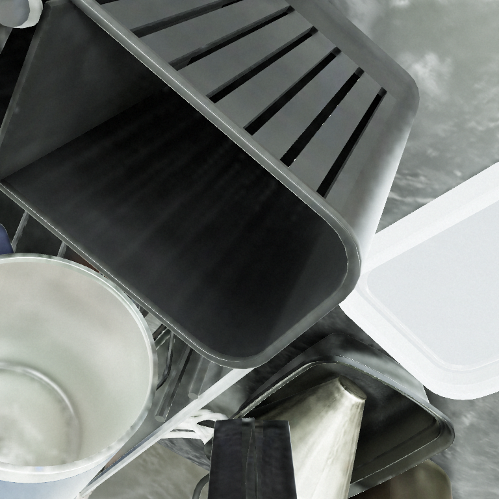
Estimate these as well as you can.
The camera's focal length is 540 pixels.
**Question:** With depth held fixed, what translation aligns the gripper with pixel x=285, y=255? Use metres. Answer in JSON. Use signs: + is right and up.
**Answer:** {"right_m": 0.012, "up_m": 0.008}

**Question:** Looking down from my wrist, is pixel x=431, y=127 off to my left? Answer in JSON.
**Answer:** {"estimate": false}

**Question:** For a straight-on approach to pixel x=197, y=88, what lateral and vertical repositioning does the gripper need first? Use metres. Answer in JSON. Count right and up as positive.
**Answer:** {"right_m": -0.011, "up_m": 0.066}

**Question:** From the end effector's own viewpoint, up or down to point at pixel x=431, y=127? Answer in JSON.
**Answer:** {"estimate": "up"}

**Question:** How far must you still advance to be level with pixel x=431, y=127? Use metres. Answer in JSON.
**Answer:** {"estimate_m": 0.209}

